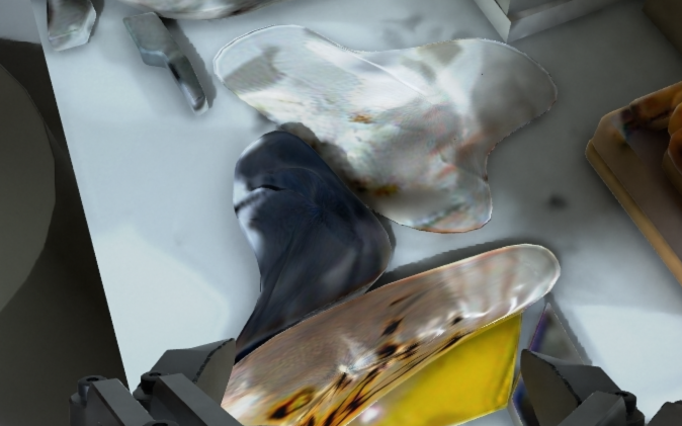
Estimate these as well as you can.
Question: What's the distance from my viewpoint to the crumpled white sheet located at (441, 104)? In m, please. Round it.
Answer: approx. 0.44 m

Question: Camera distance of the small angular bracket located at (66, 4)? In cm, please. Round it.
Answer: approx. 48 cm

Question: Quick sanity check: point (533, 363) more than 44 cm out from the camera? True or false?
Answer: false

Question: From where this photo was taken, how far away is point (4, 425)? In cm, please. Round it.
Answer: approx. 82 cm

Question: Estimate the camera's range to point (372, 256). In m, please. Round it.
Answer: approx. 0.38 m

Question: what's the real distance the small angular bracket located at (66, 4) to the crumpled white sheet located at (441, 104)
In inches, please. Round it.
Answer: approx. 10 in

